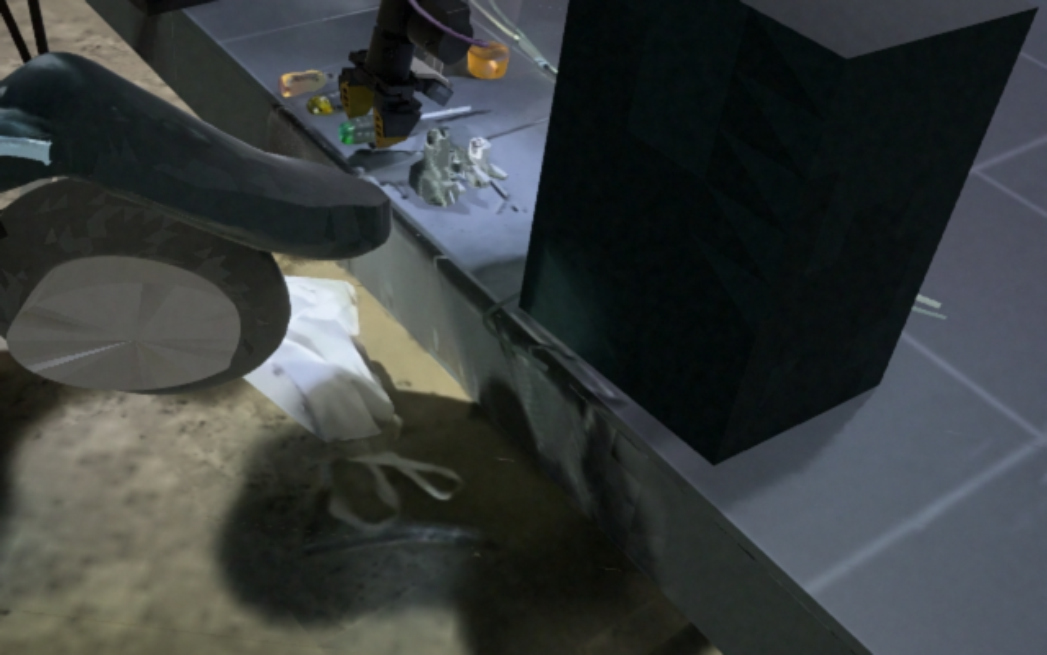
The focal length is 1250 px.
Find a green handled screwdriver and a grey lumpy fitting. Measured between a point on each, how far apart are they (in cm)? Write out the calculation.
Green handled screwdriver: at (354, 131), depth: about 158.8 cm
Grey lumpy fitting: at (427, 179), depth: about 152.6 cm
Gap in the image plane: about 11.9 cm
Depth gap = 158.8 - 152.6 = 6.2 cm
Straight-line distance = sqrt(gap in the image plane^2 + depth gap^2) = sqrt(11.9^2 + 6.2^2) = 13.4 cm
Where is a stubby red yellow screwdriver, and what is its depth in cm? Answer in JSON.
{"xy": [295, 82], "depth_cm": 166.9}
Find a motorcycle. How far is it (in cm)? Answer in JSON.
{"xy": [177, 297], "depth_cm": 125.3}
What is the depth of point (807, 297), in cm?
115.3
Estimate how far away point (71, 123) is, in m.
1.017
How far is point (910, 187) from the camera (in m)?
1.148
